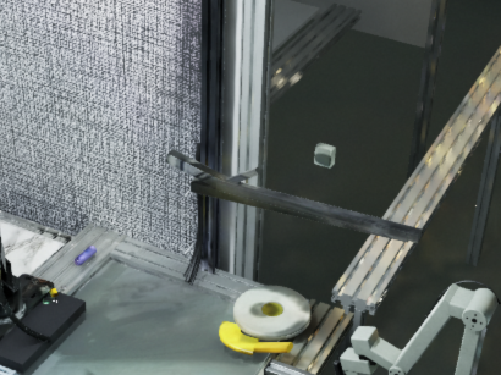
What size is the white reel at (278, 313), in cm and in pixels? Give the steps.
Physical span: about 14.1 cm
Edge pixels: (233, 313), (311, 313)
Span in pixels = 311 - 233 = 78 px
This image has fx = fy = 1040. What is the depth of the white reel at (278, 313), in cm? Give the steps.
Distance = focal length * physical span / span in pixels = 1040 * 14.1 / 78 = 188.0 cm
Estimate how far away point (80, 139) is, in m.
1.993
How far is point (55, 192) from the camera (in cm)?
209.4
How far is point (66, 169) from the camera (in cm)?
204.8
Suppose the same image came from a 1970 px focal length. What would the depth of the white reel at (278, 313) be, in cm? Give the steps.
Distance = focal length * physical span / span in pixels = 1970 * 14.1 / 78 = 356.1 cm
